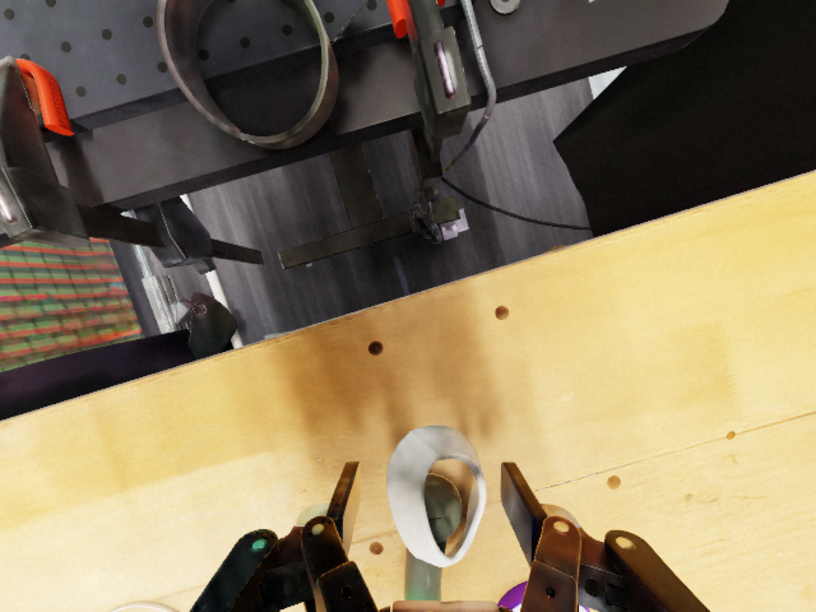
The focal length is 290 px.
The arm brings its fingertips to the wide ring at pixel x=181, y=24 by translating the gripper thirteen centimetres left, twenty-three centimetres up and one centimetre forward.
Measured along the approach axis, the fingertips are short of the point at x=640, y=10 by four centimetres.
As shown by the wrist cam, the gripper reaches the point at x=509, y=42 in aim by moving up.
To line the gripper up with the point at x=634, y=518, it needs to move thirteen centimetres right.
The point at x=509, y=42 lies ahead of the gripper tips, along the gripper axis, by four centimetres.
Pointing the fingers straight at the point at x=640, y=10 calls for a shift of thirteen centimetres right and twenty-seven centimetres up.
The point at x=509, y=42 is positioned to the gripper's right.
